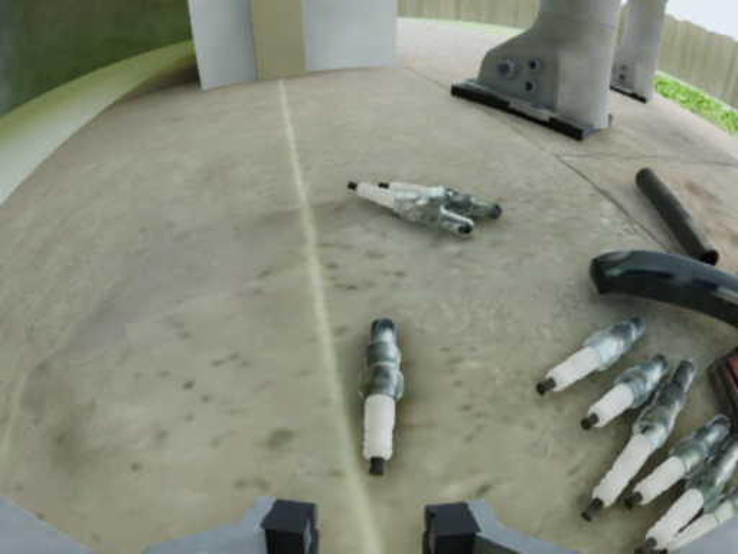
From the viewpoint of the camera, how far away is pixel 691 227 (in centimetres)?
19.2

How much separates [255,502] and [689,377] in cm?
18.5

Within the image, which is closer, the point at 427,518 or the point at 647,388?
the point at 427,518

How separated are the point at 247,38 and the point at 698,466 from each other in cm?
78.6

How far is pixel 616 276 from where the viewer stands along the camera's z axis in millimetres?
157

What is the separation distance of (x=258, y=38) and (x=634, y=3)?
902 millimetres

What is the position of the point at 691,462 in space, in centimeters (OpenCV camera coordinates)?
(13.1, 7.6, 8.7)

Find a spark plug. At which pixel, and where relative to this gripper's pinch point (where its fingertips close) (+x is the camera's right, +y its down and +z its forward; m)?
(382, 351), offset (0.005, -0.033, 0.063)

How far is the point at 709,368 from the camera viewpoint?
12.6cm

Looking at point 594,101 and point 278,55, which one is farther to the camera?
point 278,55

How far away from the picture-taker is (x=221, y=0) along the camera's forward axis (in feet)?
1.54

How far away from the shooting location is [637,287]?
0.513ft

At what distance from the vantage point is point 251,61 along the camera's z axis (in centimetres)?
57.1

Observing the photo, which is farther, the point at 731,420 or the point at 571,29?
the point at 571,29

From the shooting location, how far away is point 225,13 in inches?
19.30

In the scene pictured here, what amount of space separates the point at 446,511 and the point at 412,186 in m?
0.20

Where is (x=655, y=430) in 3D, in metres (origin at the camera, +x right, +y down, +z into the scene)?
(0.116, 0.062, 0.101)

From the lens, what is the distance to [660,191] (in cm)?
23.2
